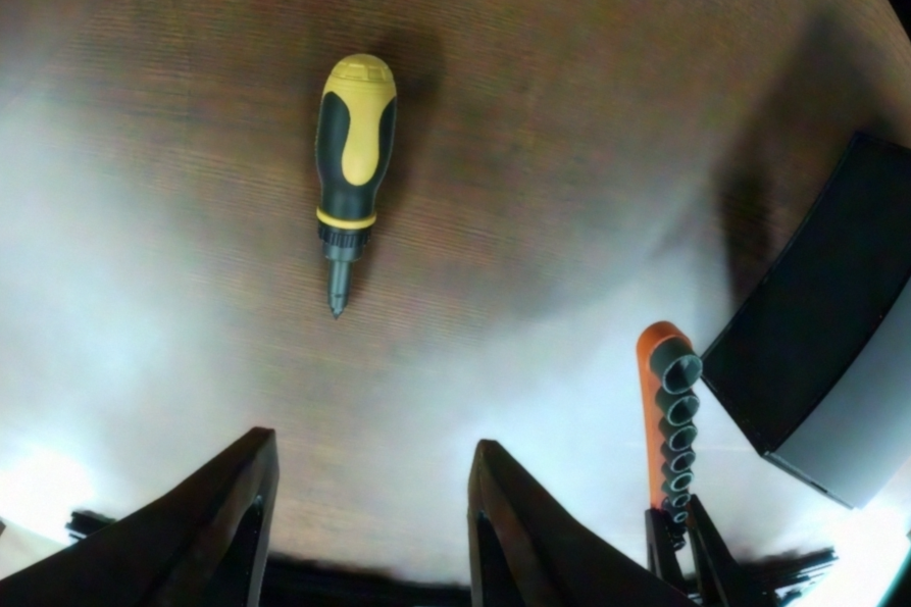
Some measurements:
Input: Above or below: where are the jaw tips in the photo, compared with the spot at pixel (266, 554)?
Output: above
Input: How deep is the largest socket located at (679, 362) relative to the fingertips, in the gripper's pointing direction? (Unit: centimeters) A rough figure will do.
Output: 5 centimetres
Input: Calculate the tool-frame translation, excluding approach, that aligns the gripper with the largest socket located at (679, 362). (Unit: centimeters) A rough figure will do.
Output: 10 centimetres right and 1 centimetre down
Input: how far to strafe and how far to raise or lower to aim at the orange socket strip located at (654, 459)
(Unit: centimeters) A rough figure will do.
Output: 11 centimetres right and 6 centimetres down
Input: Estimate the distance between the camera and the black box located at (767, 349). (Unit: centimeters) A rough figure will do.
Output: 21 centimetres
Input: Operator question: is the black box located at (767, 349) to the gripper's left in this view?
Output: no
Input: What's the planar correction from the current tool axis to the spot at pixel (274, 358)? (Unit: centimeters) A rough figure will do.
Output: 6 centimetres left and 7 centimetres down
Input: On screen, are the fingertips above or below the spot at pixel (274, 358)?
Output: below
